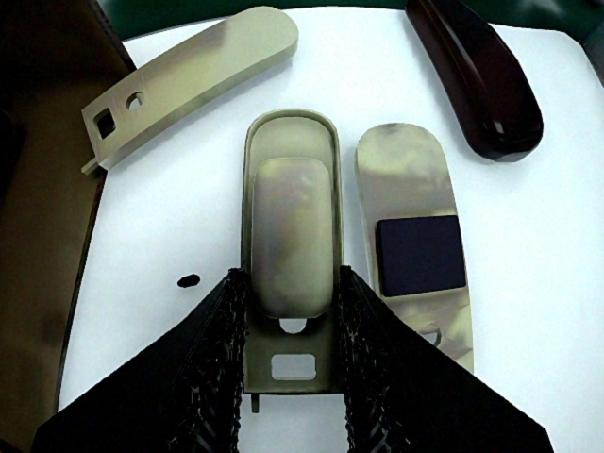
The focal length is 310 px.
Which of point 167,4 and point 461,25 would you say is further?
point 167,4

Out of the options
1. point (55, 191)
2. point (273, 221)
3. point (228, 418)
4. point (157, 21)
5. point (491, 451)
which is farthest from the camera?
point (157, 21)

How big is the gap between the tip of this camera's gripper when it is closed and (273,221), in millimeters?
23

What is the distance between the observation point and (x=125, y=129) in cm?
10.4

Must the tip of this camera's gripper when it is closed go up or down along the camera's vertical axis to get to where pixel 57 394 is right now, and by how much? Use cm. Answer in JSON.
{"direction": "down", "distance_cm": 5.8}

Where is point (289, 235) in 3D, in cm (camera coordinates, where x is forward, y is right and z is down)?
(9.1, -0.4, 0.3)

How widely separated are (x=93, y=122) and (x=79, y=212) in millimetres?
39

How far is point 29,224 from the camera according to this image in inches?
4.27

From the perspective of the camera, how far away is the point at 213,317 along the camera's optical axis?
0.216 feet

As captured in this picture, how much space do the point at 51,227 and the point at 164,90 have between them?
0.263ft

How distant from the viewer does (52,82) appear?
12.4cm

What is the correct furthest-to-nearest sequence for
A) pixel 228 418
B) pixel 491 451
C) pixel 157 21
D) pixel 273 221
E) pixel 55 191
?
pixel 157 21
pixel 55 191
pixel 273 221
pixel 228 418
pixel 491 451

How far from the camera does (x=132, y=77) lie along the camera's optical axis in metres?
0.109

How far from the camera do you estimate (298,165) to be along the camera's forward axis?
0.096 meters

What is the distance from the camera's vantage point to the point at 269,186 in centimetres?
9.4

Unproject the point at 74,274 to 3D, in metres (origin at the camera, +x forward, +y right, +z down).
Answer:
(0.105, -0.095, 0.020)

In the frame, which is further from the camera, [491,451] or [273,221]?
[273,221]

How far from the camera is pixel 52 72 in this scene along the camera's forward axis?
4.87 inches

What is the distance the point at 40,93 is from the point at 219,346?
0.585 ft

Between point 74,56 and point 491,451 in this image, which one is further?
point 74,56

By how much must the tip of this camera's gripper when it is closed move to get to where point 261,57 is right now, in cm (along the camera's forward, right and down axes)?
(0.9, -1.3, -8.5)

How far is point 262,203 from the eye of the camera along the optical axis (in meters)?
0.093

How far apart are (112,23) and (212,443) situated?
0.227 metres

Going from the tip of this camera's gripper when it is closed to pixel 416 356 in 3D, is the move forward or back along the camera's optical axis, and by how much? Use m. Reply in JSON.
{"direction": "back", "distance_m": 0.049}

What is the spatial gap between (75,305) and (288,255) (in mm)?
98

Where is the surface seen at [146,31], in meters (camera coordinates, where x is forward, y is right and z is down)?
(0.141, -0.091, -0.114)

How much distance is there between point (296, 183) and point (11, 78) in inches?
8.48
